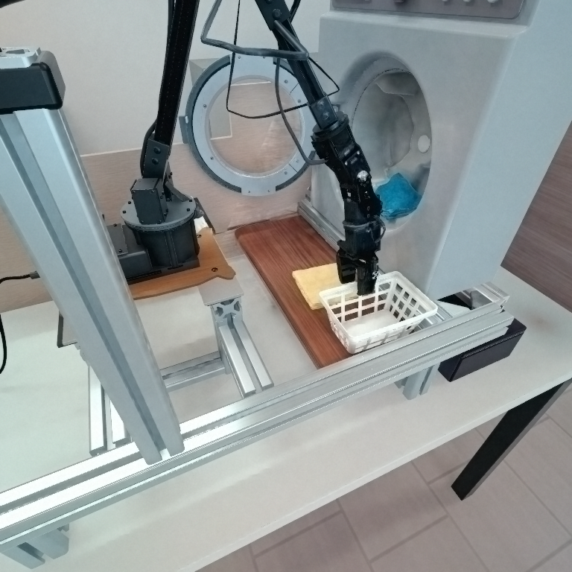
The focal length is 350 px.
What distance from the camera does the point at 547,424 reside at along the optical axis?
136.0cm

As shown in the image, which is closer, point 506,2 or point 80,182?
point 80,182

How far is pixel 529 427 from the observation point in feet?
2.883

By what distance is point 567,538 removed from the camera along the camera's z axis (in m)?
1.078

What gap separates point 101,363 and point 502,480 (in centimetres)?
142.5

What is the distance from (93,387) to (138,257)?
173 millimetres

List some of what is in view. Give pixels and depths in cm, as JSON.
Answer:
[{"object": "white basket", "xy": [380, 326], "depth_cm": 56.5}]

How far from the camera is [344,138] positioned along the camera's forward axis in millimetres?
438

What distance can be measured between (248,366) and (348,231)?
0.238m

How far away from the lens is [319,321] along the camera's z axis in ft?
1.891

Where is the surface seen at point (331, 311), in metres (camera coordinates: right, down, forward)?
(0.064, 0.037, 0.503)

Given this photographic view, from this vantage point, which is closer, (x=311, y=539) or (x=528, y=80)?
(x=528, y=80)

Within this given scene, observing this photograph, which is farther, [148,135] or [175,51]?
[148,135]

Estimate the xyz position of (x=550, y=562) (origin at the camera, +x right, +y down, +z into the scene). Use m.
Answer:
(0.774, 0.811, 1.031)

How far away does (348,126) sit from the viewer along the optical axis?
0.432 m

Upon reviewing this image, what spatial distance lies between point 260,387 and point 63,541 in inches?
10.86

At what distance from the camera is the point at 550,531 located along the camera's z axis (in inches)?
42.95

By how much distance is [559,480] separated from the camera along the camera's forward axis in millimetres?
1204
